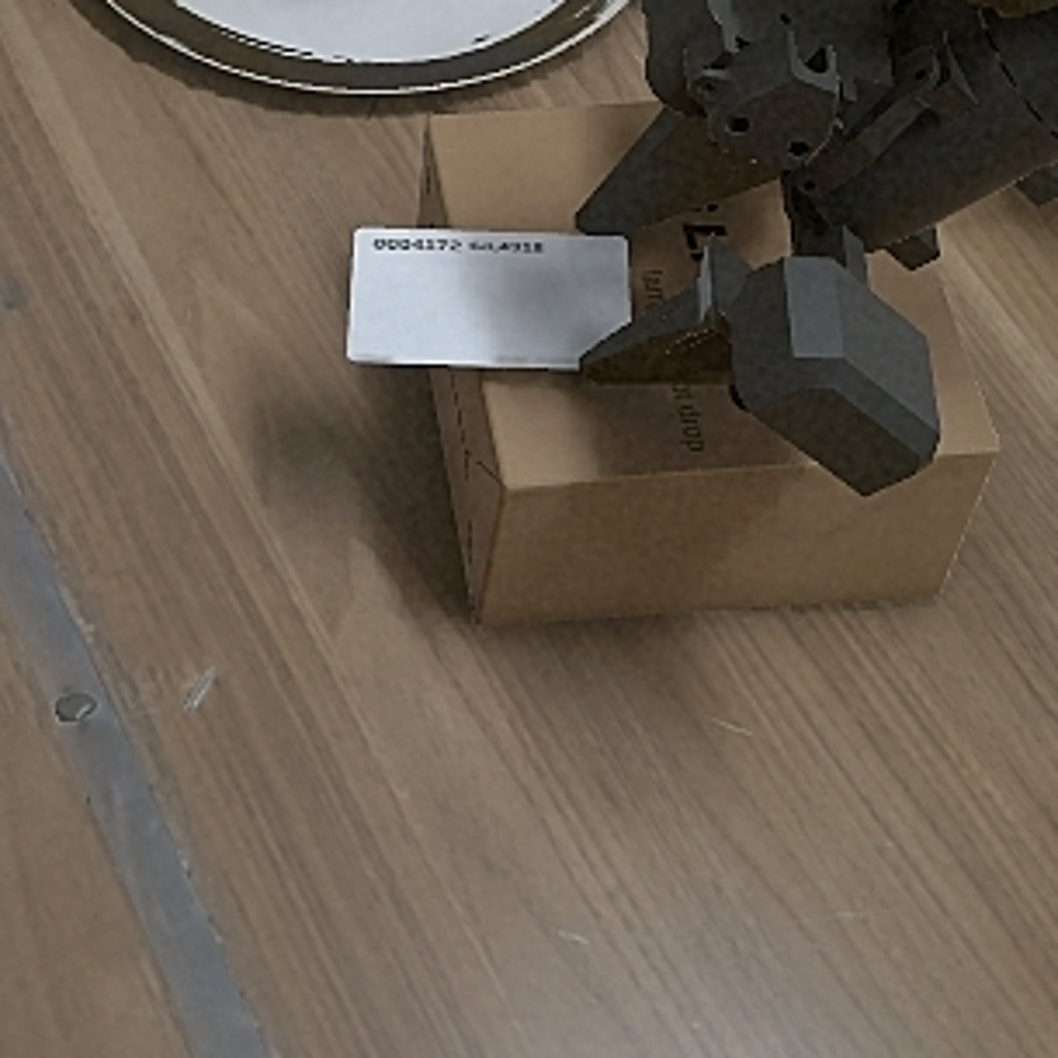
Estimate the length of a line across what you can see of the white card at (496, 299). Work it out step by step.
True size ≈ 8.6 cm
Edges: (350, 294), (630, 304)
Apparent size = √((630 - 350)² + (304 - 294)²) = 280 px
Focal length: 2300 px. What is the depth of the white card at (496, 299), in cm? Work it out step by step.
Distance = focal length · true size / apparent size = 2300 · 8.6 / 280 = 70.6 cm
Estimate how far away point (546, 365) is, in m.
0.688
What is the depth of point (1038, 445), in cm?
79.7
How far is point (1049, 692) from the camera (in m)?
0.735
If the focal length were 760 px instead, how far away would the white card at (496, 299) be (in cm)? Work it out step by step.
Distance = focal length · true size / apparent size = 760 · 8.6 / 280 = 23.3 cm
